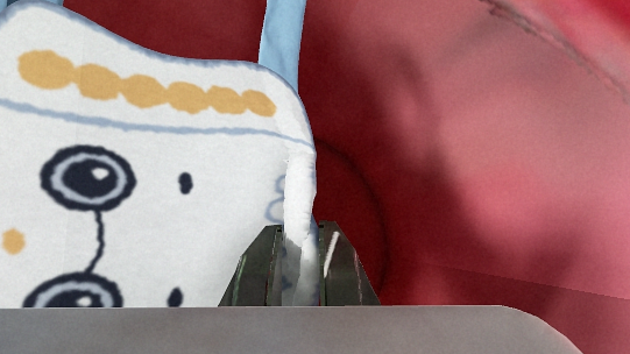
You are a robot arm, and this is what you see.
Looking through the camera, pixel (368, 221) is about 0.41 m away.
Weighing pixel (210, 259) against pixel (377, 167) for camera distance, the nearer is pixel (210, 259).
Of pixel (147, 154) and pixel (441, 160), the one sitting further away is pixel (441, 160).
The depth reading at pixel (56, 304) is 0.10 m.
